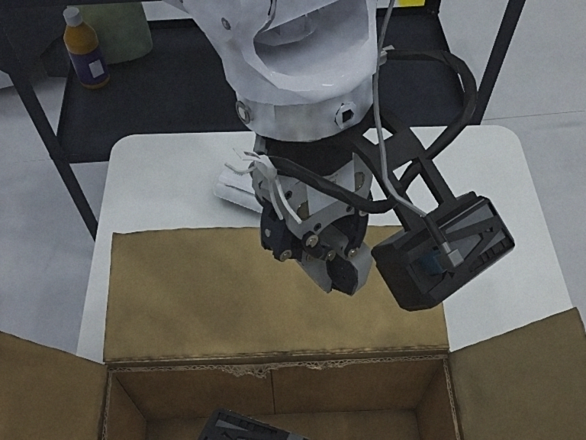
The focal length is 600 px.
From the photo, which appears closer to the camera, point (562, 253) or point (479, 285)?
point (479, 285)

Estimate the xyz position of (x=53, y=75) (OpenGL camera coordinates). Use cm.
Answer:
(-68.8, 41.4, -173.2)

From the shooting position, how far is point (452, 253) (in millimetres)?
279

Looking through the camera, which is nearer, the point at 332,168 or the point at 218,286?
the point at 332,168

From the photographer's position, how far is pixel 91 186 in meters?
1.572

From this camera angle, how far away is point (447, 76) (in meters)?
1.278

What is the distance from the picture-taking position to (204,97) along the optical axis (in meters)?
1.245

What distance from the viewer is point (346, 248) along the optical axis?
0.403 m

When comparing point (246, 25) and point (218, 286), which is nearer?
point (246, 25)

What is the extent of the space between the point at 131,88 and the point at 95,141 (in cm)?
15.5

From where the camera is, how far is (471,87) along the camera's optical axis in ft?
1.052

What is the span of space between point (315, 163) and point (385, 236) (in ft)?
0.823

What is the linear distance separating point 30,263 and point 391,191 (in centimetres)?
134.2

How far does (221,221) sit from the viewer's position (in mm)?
802

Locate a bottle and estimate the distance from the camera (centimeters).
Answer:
(93, 56), 119.3 centimeters

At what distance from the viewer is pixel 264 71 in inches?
11.43

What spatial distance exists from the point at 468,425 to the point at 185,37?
1.101 meters

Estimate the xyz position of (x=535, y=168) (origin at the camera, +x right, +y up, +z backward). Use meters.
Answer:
(0.643, 0.137, -1.603)
